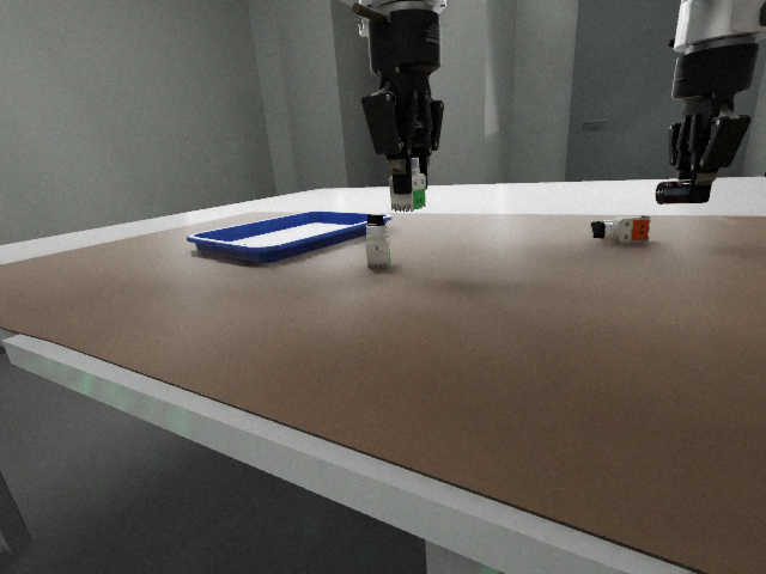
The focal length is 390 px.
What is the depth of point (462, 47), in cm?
205.3
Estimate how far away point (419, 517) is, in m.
0.185
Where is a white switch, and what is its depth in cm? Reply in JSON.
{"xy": [420, 184], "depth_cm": 45.7}
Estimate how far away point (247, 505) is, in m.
1.099
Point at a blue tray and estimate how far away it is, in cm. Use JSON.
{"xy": [292, 231], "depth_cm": 85.6}
